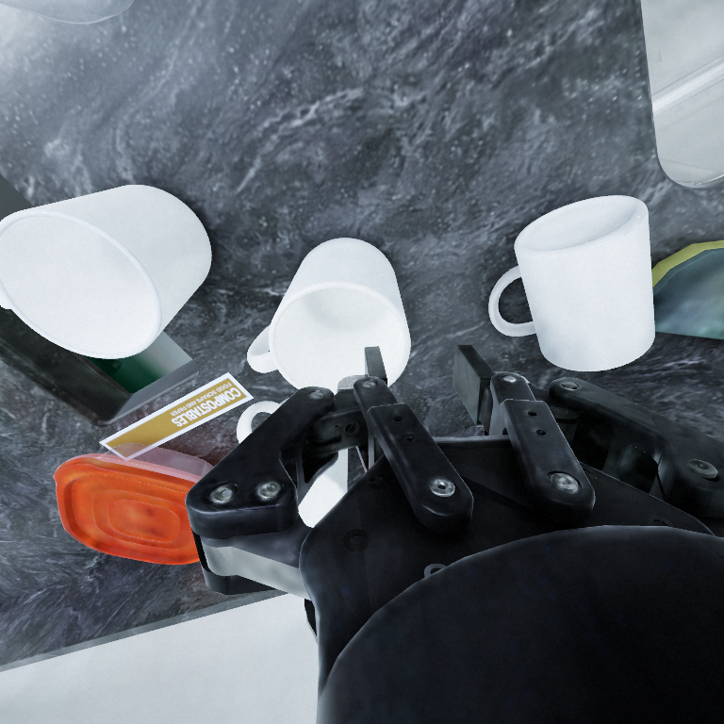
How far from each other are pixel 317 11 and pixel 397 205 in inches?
4.11

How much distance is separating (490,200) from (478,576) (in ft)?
0.806

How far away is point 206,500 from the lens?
77 mm

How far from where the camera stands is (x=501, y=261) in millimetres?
259

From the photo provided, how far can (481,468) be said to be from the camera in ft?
0.291

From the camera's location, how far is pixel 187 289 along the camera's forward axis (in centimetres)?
21.6

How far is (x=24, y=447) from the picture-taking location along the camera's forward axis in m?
0.379

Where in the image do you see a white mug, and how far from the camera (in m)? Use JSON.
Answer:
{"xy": [69, 255], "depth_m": 0.216}

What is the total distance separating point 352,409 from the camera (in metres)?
0.123

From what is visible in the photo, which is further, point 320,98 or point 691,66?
point 691,66

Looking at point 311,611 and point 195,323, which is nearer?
point 311,611

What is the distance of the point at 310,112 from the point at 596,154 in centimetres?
17.4

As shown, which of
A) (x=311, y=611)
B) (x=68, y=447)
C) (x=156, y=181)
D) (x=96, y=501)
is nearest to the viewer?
(x=311, y=611)

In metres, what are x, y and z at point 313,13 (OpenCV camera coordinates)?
(-0.025, -0.180, 0.186)

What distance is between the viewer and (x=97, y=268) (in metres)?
0.236

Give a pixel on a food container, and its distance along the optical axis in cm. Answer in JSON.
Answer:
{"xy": [167, 462], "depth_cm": 35.5}

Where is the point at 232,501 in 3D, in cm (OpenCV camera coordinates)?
(-2.8, 3.0, 7.6)

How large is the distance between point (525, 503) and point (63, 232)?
26.5 centimetres

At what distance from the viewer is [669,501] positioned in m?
0.086
